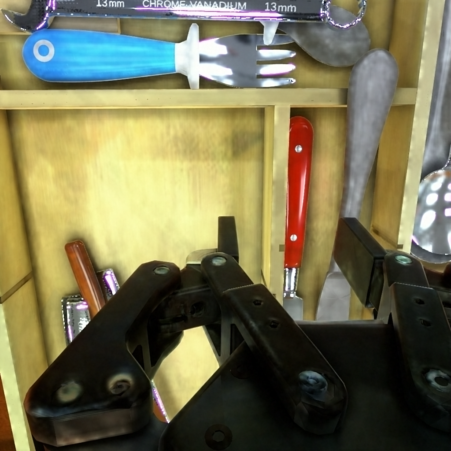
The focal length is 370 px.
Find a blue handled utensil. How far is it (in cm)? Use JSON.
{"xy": [229, 60], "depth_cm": 19.2}
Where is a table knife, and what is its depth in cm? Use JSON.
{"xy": [366, 119], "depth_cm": 16.7}
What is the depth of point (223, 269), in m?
0.12
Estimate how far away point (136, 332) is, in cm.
9.4
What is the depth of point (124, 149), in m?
0.21
